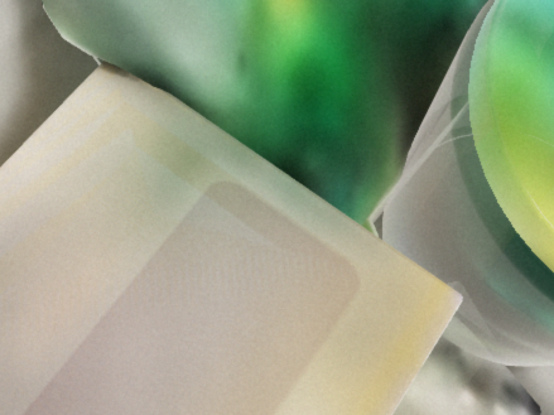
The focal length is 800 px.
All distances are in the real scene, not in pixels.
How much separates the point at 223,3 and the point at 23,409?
0.08 meters

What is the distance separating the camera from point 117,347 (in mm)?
142

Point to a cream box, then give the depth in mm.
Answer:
(206, 410), 140 mm

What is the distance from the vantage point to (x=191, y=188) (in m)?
0.15

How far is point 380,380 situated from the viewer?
0.15 meters

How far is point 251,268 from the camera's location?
15.0 cm

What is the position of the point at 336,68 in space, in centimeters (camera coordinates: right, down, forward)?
(1.4, -3.2, 18.6)

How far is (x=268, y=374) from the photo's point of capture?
144 millimetres

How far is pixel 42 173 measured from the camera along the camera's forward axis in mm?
151

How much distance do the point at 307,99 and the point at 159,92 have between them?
0.121 feet

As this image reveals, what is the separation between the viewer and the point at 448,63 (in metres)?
0.23

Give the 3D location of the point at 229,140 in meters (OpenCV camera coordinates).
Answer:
(-0.010, -0.013, 0.159)

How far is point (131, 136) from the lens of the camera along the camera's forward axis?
0.16m
